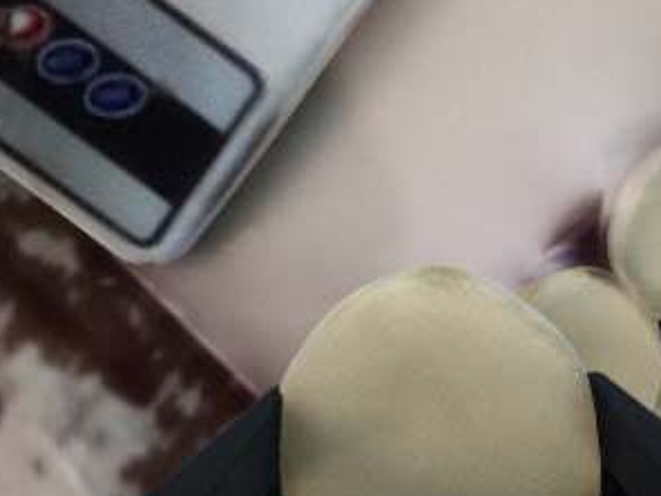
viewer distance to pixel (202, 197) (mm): 173
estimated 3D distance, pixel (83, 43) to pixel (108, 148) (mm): 27
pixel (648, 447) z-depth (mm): 76
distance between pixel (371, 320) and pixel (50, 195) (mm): 117
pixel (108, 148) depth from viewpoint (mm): 174
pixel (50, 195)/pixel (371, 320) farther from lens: pixel (50, 195)
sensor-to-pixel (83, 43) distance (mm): 167
